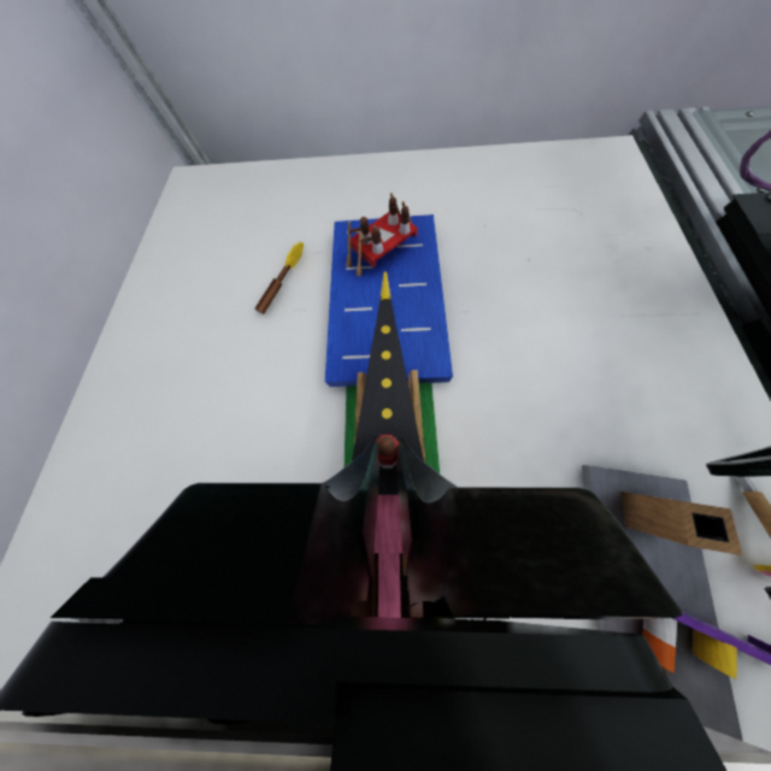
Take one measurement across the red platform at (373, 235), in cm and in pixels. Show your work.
Real size ≈ 7.4 cm
Opposite edges: (348, 253), (409, 210)
Apparent size = sqrt((409 - 348)^2 + (253 - 210)^2) = 75 px
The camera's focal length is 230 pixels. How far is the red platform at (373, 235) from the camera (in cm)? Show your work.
Distance from the camera = focal length * real size / apparent size = 230 * 7.4 / 75 = 22.7 cm
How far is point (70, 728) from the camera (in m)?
0.02
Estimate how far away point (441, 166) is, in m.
0.33
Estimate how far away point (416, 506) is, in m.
0.07
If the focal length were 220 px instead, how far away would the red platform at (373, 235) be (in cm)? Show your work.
Distance from the camera = focal length * real size / apparent size = 220 * 7.4 / 75 = 21.7 cm
